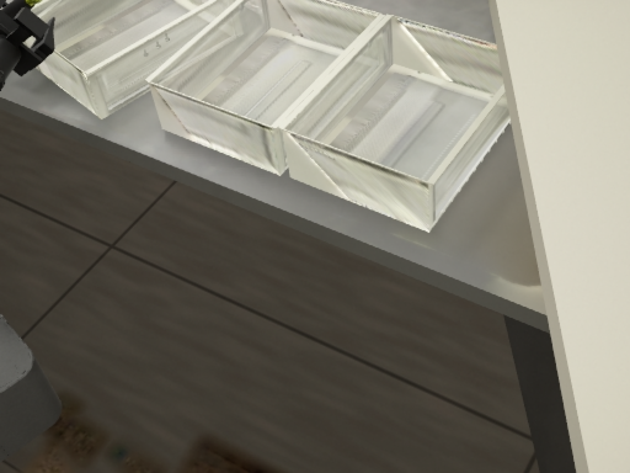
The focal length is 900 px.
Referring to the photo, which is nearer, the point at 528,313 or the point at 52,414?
the point at 528,313

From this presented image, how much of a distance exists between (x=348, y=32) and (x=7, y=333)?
949mm

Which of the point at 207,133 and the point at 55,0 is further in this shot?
the point at 55,0

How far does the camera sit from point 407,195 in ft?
4.152

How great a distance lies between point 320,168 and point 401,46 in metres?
0.323

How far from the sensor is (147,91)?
1587 mm

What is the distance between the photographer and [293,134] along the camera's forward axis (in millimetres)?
1323

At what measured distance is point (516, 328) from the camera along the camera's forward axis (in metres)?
1.932

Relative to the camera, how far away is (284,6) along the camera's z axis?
162.2cm

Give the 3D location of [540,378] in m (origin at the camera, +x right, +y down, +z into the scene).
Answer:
(0.430, 0.271, 1.707)

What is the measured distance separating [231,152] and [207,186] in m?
0.068

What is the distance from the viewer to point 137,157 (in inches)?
58.90

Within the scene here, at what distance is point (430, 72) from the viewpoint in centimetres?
153.2

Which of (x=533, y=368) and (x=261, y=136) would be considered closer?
(x=261, y=136)

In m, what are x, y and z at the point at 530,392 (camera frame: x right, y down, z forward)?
(0.440, 0.317, 1.829)

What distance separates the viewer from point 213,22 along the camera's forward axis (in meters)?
1.534

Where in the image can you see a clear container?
(286,43)

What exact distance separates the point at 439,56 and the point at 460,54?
0.135 feet
